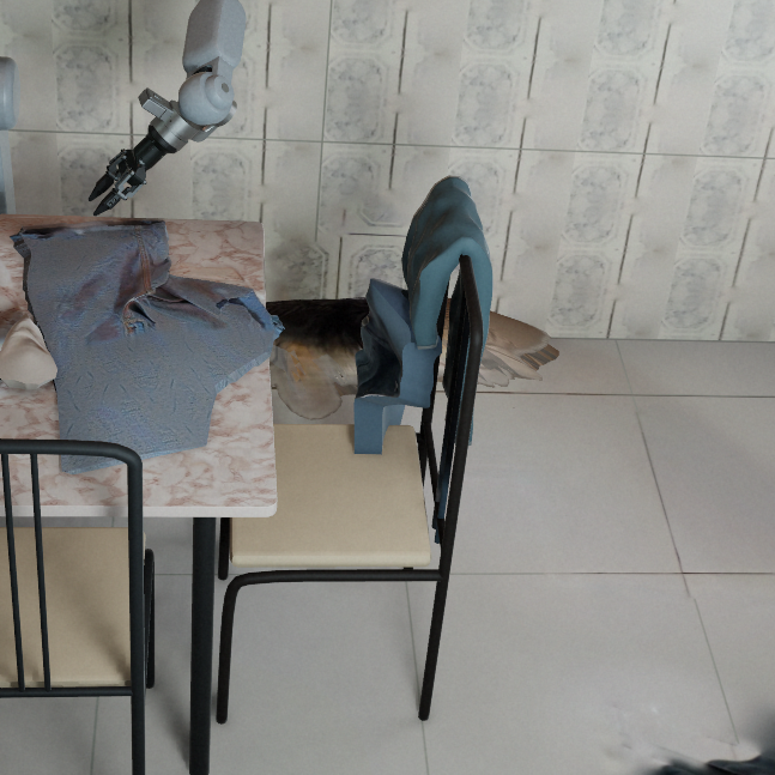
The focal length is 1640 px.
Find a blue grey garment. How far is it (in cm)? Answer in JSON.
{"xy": [164, 368], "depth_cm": 275.7}
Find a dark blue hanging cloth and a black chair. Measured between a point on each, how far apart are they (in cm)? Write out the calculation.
Dark blue hanging cloth: pixel (406, 367), depth ≈ 298.4 cm
Black chair: pixel (365, 491), depth ≈ 306.1 cm
Gap in the image plane ≈ 24.8 cm
Depth gap = 306.1 − 298.4 = 7.7 cm
Total distance = √(gap in the image plane² + depth gap²) = √(24.8² + 7.7²) = 26.0 cm
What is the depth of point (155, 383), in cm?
272.2
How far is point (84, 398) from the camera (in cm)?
267.4
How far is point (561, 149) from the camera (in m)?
3.912
